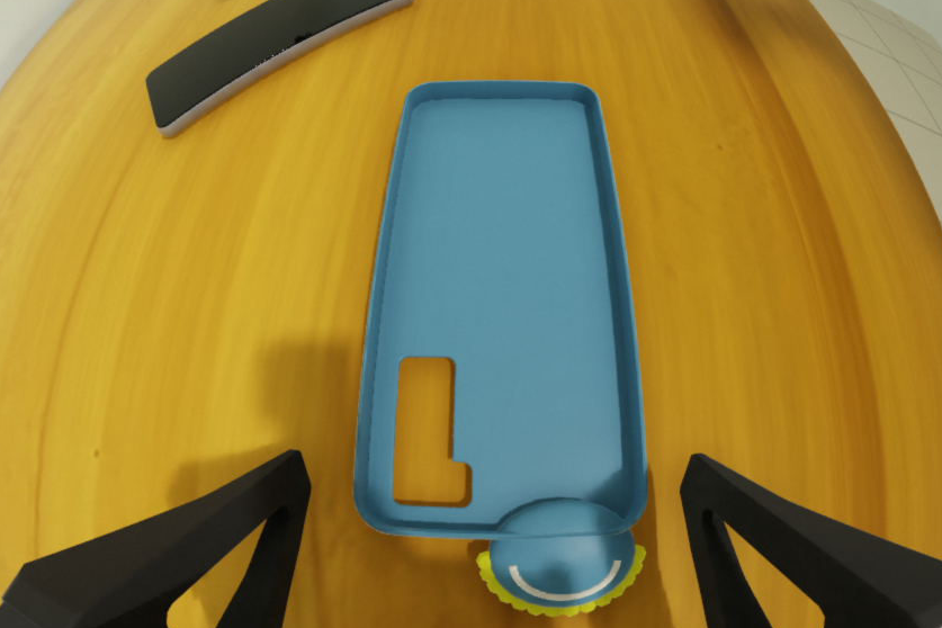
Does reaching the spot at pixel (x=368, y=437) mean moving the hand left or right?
left
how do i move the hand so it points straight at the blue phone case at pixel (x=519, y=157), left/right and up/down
You'd go 0.9 centimeters to the right and 6.8 centimeters up.
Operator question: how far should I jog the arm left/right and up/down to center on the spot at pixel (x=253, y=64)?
Correction is 12.3 centimeters to the left and 12.2 centimeters up.
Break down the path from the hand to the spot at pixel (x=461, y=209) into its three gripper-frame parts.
The fingertips need to go 1.2 centimeters to the left, 5.1 centimeters up and 7.4 centimeters forward.
